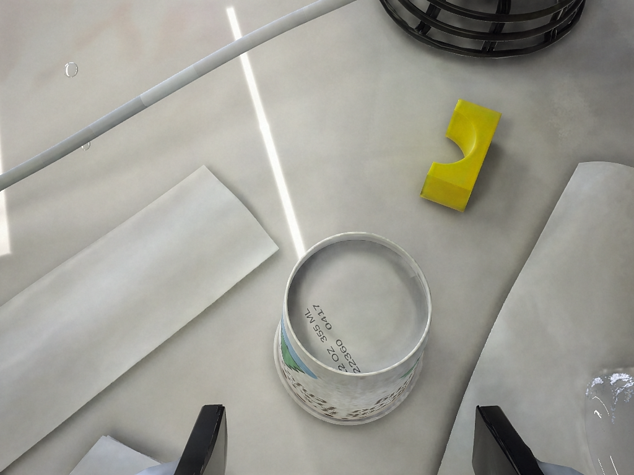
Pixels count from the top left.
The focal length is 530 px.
Input: Figure out whether the power cable at (37, 166) or the spot at (427, 161) is nearer the camera.
Output: power cable at (37, 166)
Input: What is the distance between the camera and the black round wire holder at (425, 24)? Report lengths in m. No need to be exact. Digits only.
Output: 0.39
Input: Is it the case that the spot at (210, 9) lies farther from the camera than the spot at (576, 177)?
Output: Yes.
Input: How far does the spot at (108, 182) lie from the point of view of this shot? Report lengths in m. No need to be exact. Digits only.
Output: 0.37
Input: Say the depth of the yellow block at (471, 126). Report lengths in m. No need to be exact. Digits only.
Output: 0.34
Input: Which is the far one, the spot at (28, 44) or the spot at (33, 224)?
Output: spot at (28, 44)
